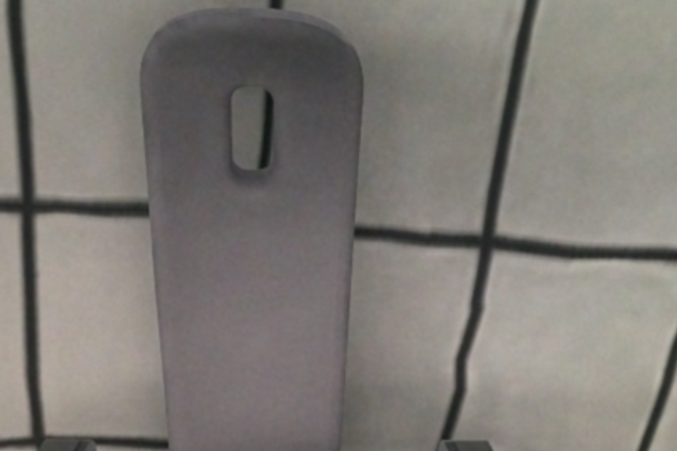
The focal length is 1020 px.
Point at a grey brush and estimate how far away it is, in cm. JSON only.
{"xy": [249, 396], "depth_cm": 13.7}
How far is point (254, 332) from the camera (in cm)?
13.0
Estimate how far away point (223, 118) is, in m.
0.115
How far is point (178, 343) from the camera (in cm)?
13.1
